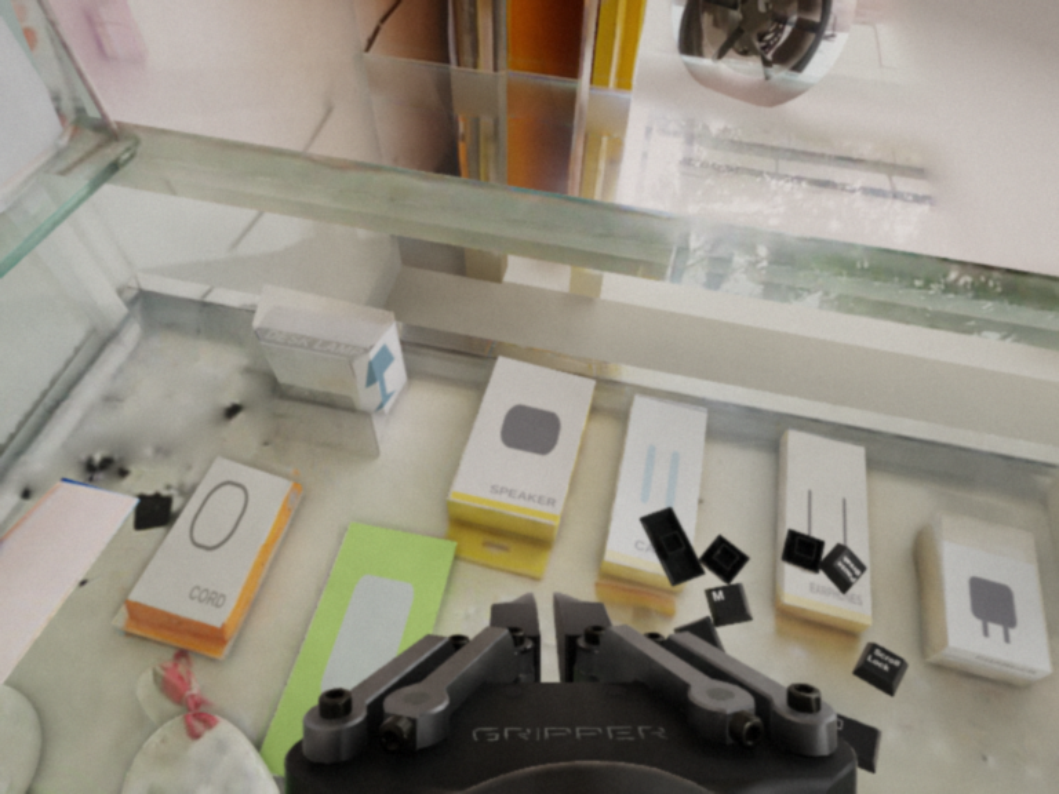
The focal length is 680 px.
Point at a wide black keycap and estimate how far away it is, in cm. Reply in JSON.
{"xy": [672, 538], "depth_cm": 33.6}
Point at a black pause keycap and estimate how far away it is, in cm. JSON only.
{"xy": [839, 558], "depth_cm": 32.6}
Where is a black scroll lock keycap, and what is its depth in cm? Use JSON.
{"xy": [880, 665], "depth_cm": 30.1}
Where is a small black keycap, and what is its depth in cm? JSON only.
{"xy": [794, 556], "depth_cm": 33.0}
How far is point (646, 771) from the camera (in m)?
0.086
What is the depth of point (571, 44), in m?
1.257
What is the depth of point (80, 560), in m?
0.326
